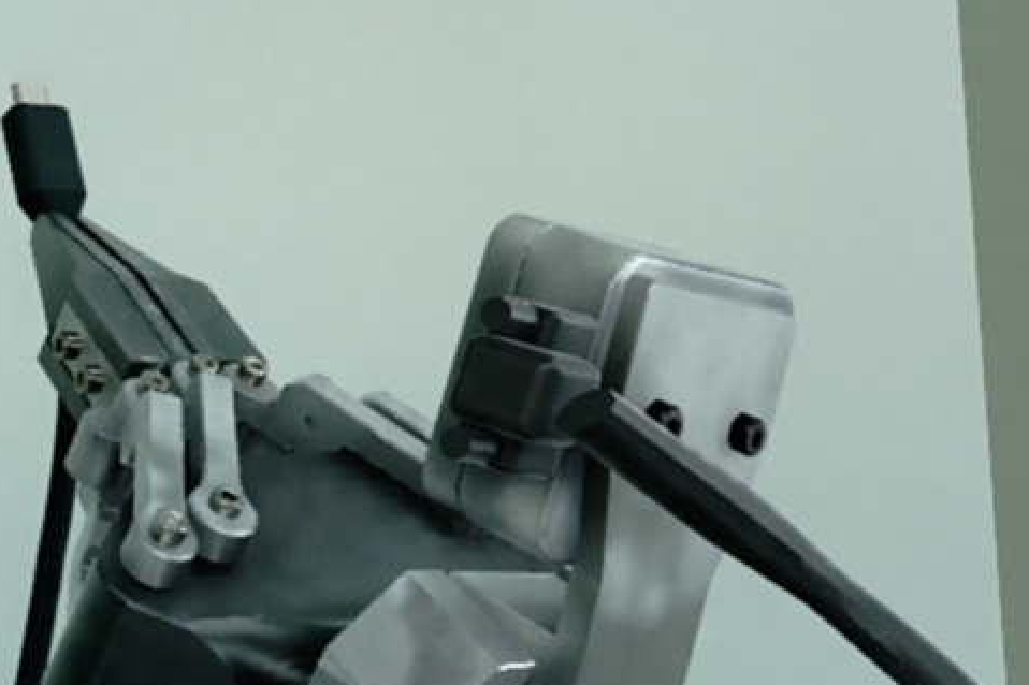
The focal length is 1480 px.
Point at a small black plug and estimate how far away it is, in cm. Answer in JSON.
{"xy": [41, 140], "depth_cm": 30.9}
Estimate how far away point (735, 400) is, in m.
0.195
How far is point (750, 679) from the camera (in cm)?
43.6
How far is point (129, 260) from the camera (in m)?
0.289
